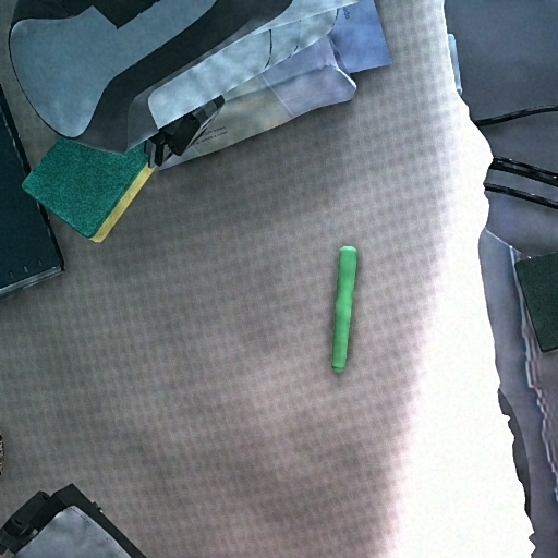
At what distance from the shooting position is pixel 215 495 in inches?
49.34

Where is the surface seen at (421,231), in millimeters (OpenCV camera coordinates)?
(106, -35, 1245)

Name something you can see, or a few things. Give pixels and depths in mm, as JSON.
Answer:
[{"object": "green stick", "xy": [340, 342], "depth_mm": 1239}]

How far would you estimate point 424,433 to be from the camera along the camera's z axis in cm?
123.1

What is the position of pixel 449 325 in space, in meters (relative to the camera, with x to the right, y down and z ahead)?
(0.126, 0.034, 1.235)

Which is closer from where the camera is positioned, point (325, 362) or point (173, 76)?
point (173, 76)

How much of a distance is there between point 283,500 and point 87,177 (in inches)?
11.55

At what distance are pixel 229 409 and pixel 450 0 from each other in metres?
0.836

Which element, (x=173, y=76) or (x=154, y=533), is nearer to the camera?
(x=173, y=76)

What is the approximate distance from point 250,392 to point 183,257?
0.116 meters

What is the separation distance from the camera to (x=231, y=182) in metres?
1.274

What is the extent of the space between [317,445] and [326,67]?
0.280m

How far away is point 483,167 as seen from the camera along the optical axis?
1.241m

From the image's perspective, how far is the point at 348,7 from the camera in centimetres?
126.5

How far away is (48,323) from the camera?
1289 mm

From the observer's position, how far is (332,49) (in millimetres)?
1261

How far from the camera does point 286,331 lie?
125.6cm
